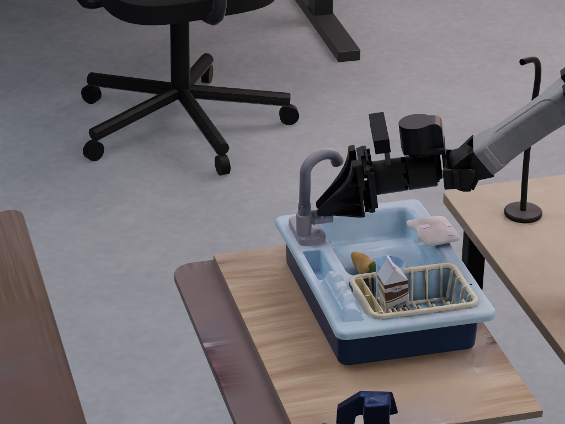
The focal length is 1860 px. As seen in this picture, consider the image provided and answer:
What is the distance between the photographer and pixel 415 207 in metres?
3.281

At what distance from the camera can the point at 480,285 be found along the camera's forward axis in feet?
11.942

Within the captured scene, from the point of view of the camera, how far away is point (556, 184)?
3.605m

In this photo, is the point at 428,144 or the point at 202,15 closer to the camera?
the point at 428,144

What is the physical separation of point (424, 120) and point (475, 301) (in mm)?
310

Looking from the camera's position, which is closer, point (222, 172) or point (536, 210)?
point (536, 210)

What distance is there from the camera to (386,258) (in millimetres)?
2974

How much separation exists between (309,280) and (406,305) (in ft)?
0.585

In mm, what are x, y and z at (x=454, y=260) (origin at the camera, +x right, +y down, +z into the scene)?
(289, 81, 3122)

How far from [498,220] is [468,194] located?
112 millimetres

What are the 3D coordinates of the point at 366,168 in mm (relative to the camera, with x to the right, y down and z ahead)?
(138, -71, 3037)

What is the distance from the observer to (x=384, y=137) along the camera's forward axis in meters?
3.006

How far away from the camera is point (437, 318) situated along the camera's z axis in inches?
116.57

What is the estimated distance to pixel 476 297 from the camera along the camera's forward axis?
118.27 inches

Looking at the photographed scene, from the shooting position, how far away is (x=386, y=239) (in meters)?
3.288

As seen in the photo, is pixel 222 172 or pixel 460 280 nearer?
pixel 460 280

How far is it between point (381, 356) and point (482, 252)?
1.593 ft
